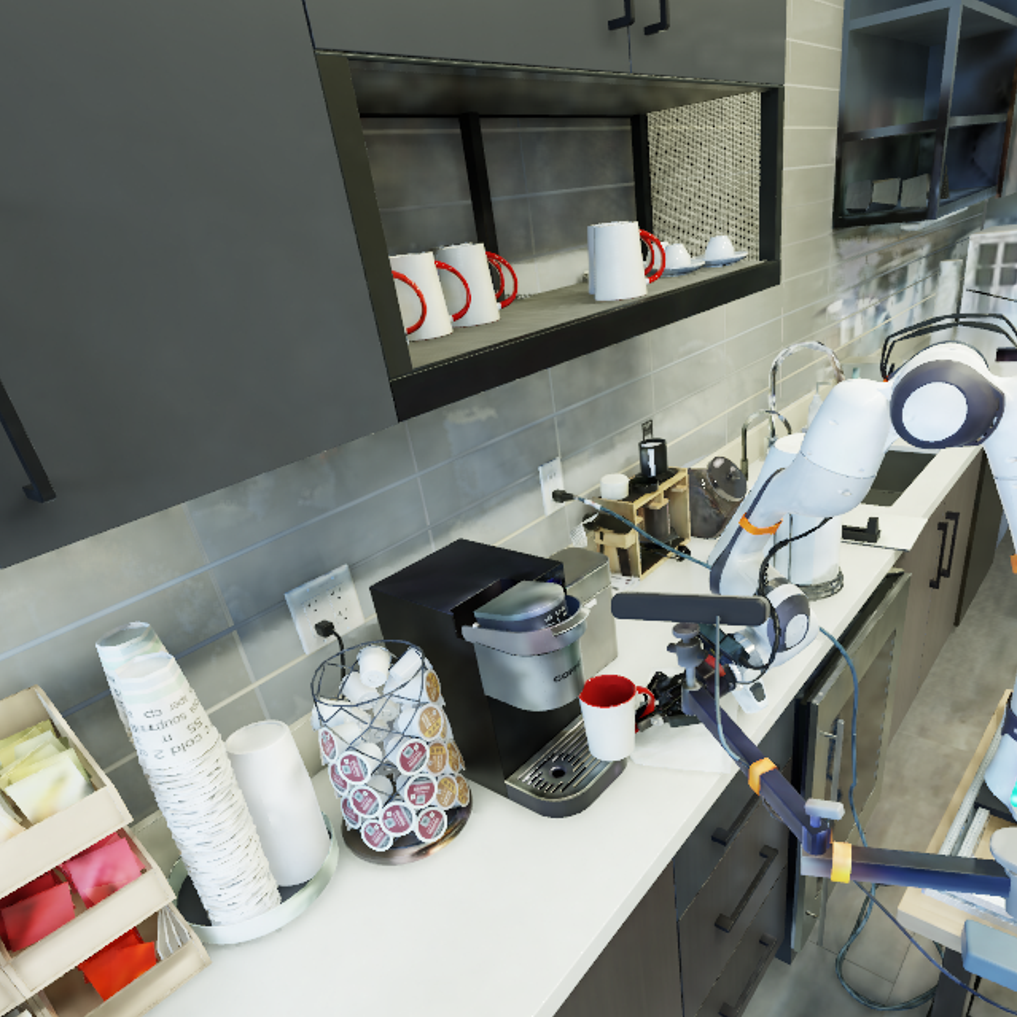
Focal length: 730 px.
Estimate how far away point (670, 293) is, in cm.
123.7
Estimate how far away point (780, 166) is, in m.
1.446
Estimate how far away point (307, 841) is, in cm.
101.1
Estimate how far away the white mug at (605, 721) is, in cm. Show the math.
True size ≈ 13.1 cm
Edges: (590, 752), (628, 678)
Apparent size = √((628 - 590)² + (752 - 678)²) = 83 px
Distance from the camera = focal length · true size / apparent size = 730 · 13.1 / 83 = 115.2 cm
